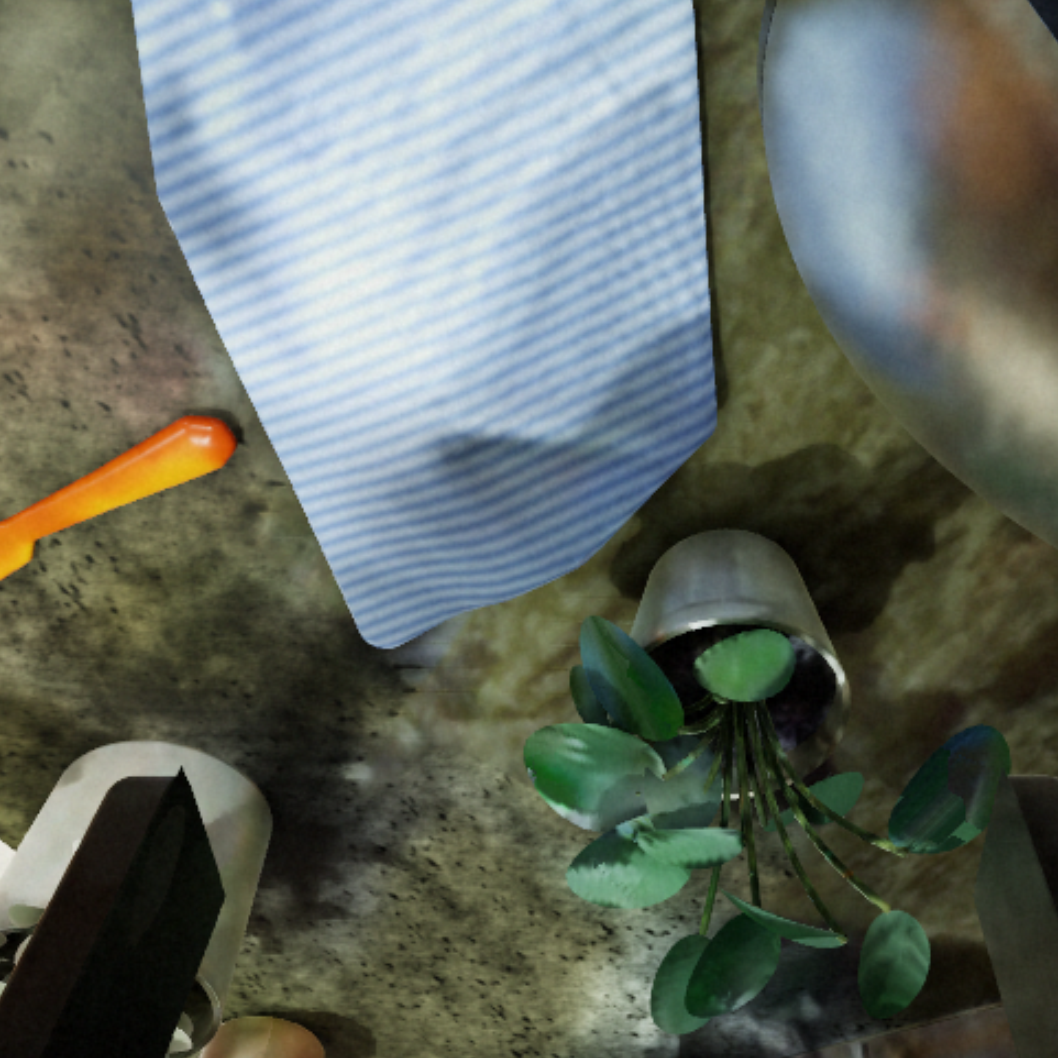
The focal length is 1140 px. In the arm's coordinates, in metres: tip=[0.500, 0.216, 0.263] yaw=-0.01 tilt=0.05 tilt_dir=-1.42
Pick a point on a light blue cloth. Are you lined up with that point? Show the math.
Light blue cloth: at (480, 262)
Going straight down, the gripper lands at: (624, 135)
Gap right in the picture ≈ -0.043 m
Gap up in the picture ≈ -0.035 m
Picture right, in the arm's axes = (cos(yaw), sin(yaw)) = (cos(-0.01), sin(-0.01)) = (1.000, -0.010)
Picture up, in the arm's axes = (-sin(yaw), cos(yaw)) = (0.010, 1.000)
Move = gap right · picture right + gap up · picture up = -0.043 · (1.000, -0.010) + (-0.035) · (0.010, 1.000) = (-0.043, -0.035) m
Target = tip + move = (0.500, 0.216) + (-0.043, -0.035) = (0.457, 0.181) m
Distance to move = √((-0.043)² + (-0.035)²) = 0.055 m
Lined up (within 0.02 m)? 0.055 ≥ 0.02, so no
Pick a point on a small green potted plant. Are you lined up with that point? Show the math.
Small green potted plant: at (731, 674)
Going straight down, the gripper lands at: (624, 135)
Gap right in the picture ≈ 0.032 m
Gap up in the picture ≈ -0.151 m
Picture right, in the arm's axes = (cos(yaw), sin(yaw)) = (cos(-0.01), sin(-0.01)) = (1.000, -0.010)
Picture up, in the arm's axes = (-sin(yaw), cos(yaw)) = (0.010, 1.000)
Move = gap right · picture right + gap up · picture up = 0.032 · (1.000, -0.010) + (-0.151) · (0.010, 1.000) = (0.030, -0.151) m
Target = tip + move = (0.500, 0.216) + (0.030, -0.151) = (0.530, 0.065) m
Distance to move = √(0.030² + (-0.151)²) = 0.154 m
Lined up (within 0.02 m)? 0.154 ≥ 0.02, so no
